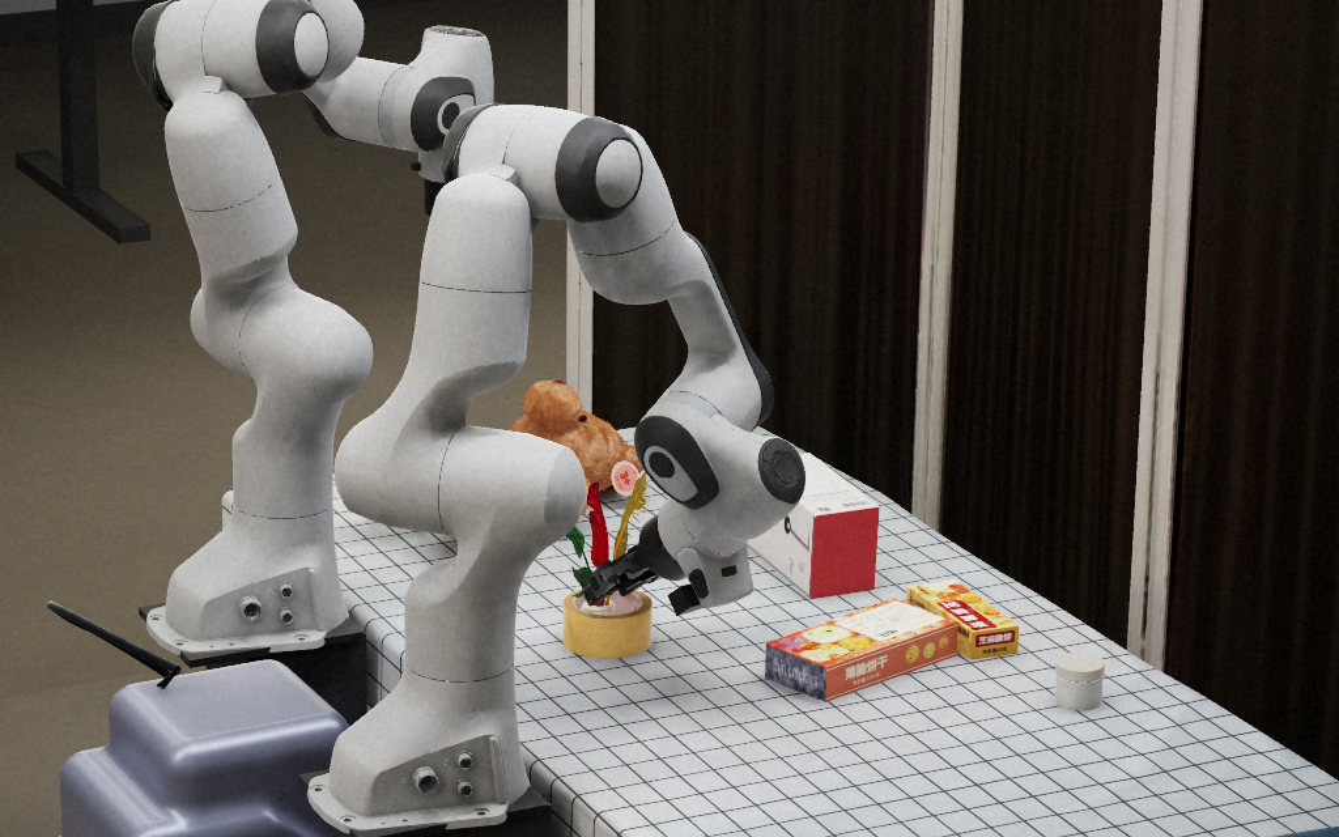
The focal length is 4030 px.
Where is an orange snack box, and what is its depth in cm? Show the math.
Position in the image: (817, 674)
Edges: (771, 681), (949, 618)
Size in the image = sqrt((949 - 771)^2 + (681 - 618)^2) = 189 px
Real size ≈ 21.8 cm
Distance from the camera = focal length * real size / size in the image = 4030 * 21.8 / 189 = 464.8 cm
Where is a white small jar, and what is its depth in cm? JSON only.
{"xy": [1072, 700], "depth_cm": 430.3}
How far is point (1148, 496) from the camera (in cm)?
496.4
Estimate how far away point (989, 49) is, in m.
5.180
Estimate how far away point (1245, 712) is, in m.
5.000
